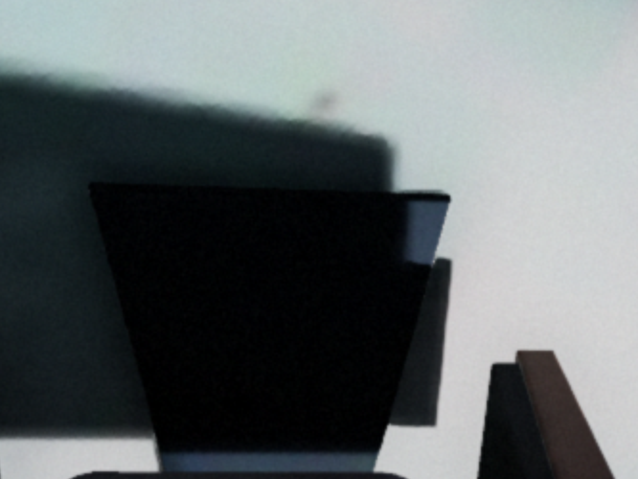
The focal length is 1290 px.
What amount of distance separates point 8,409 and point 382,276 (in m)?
0.054

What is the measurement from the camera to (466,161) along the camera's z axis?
0.514ft

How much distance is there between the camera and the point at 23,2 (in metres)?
0.144

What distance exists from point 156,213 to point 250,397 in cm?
3.0

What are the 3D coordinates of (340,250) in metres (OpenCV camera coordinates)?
(0.003, 0.001, 0.159)

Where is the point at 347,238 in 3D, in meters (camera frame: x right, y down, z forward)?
(0.003, 0.000, 0.158)

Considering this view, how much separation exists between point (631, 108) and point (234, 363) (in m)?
0.058

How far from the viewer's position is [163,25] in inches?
5.74

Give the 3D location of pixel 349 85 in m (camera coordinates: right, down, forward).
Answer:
(0.003, -0.018, 0.151)

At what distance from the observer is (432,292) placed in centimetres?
16.6

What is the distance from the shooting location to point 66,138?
15.3cm

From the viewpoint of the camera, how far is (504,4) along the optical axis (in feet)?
0.481

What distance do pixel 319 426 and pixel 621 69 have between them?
0.061m

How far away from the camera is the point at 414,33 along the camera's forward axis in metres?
0.148

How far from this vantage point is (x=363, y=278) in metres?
0.162

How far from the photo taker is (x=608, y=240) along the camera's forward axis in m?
0.163

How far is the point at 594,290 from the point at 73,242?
0.066 meters
